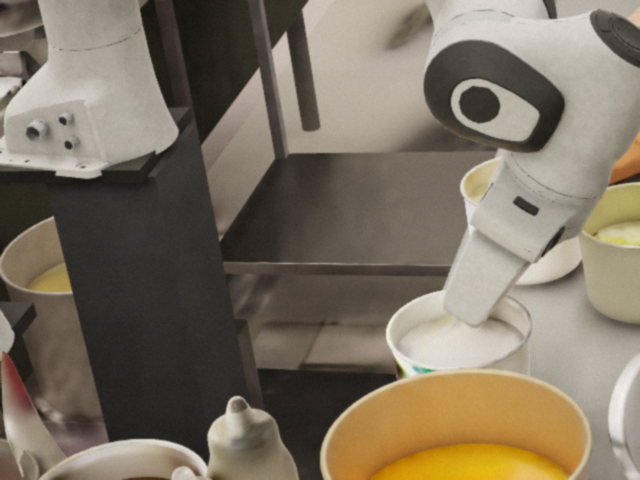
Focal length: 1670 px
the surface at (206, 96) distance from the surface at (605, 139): 201 cm
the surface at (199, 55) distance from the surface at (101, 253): 130 cm
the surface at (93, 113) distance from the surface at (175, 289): 24 cm
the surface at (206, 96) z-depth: 326 cm
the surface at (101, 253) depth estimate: 198 cm
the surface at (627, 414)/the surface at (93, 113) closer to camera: The surface at (627, 414)
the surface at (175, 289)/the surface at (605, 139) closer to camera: The surface at (605, 139)
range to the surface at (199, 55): 322 cm
